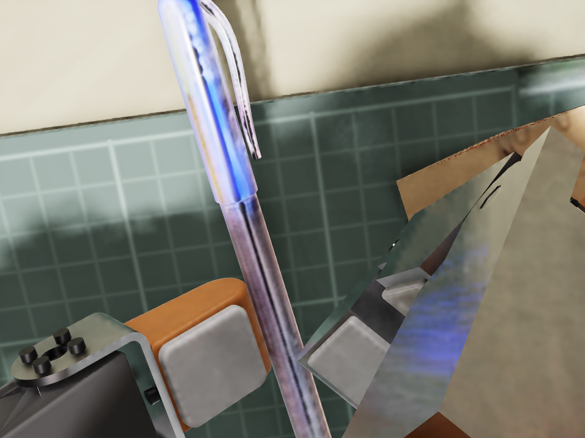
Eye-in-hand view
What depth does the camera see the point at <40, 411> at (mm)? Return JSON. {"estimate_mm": 174}
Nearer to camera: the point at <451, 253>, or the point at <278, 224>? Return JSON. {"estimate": "point at <451, 253>"}
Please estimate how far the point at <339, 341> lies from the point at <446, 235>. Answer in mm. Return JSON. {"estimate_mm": 62}
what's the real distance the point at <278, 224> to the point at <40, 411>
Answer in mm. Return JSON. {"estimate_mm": 108}
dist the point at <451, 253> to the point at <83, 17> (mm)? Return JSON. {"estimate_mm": 163}
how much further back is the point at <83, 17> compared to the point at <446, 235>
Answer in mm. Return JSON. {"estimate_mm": 108}
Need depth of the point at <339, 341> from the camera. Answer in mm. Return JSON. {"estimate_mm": 192}
